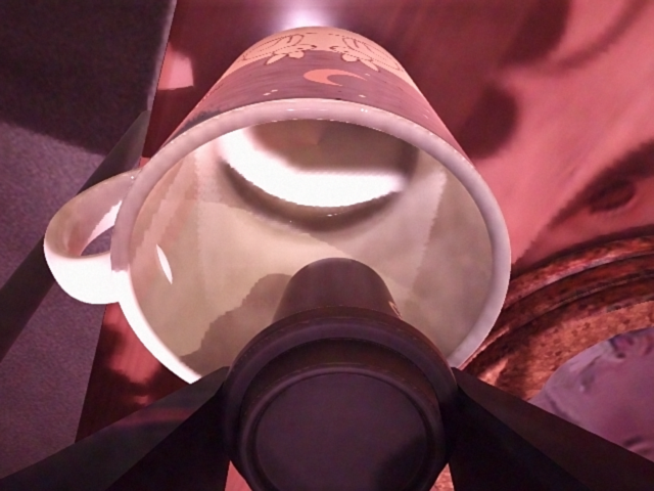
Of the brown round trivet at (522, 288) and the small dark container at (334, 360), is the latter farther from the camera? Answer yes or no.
No
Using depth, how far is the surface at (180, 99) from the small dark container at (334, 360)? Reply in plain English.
In the real scene, the surface at (180, 99) and the small dark container at (334, 360) are separated by 0.127 m, point to point.
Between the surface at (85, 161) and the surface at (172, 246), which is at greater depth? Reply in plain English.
Measured from the camera, the farther of the surface at (85, 161) and the surface at (172, 246) is the surface at (85, 161).
